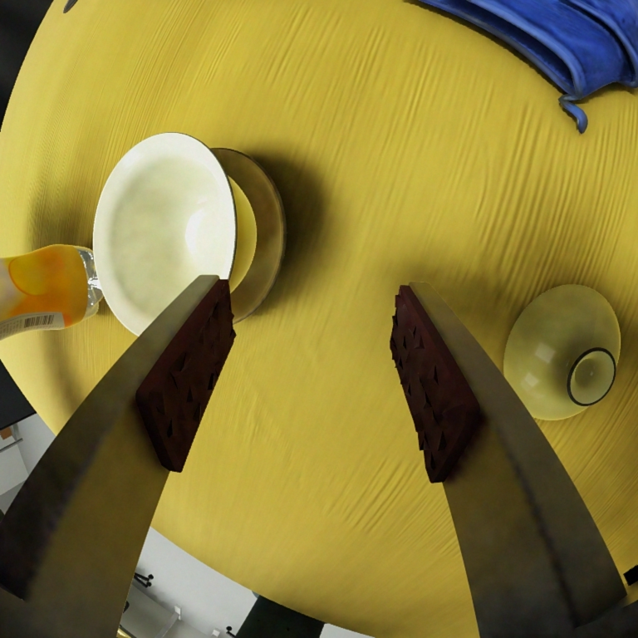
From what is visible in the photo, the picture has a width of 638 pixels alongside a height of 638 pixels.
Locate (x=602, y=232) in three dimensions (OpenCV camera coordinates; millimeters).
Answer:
(143, -44, 108)

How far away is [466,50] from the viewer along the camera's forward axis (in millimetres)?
107

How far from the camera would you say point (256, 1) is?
0.129 meters

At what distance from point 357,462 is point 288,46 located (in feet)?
0.827

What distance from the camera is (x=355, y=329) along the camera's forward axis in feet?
0.520

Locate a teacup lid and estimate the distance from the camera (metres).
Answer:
[557, 341], 0.114 metres

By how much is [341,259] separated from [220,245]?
6.5 cm

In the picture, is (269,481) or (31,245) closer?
(269,481)

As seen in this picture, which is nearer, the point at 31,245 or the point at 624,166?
the point at 624,166

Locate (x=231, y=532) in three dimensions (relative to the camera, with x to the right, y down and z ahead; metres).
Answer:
(-0.080, 0.195, 0.233)

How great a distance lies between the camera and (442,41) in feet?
0.360

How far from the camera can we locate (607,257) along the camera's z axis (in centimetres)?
10.9

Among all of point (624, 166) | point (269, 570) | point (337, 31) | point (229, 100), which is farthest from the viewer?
point (269, 570)

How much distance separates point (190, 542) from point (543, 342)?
0.369m

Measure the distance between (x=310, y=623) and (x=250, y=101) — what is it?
0.517 meters

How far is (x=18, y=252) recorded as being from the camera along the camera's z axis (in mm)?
269

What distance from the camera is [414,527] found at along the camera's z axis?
17.4 cm

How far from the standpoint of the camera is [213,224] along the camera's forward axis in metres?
0.158
